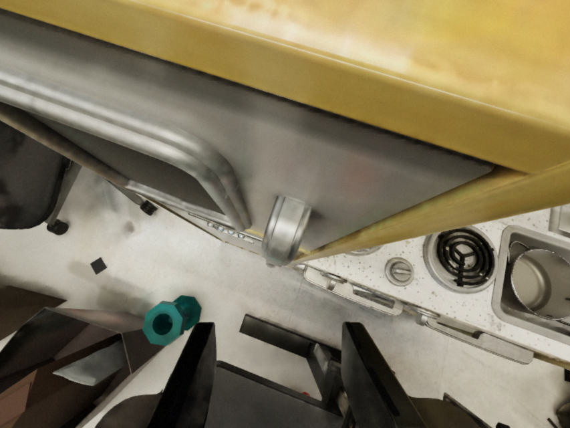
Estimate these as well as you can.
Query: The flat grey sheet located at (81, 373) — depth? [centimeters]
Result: 54.3
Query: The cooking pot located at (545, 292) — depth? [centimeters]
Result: 54.7
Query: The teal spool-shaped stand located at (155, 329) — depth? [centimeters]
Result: 74.8
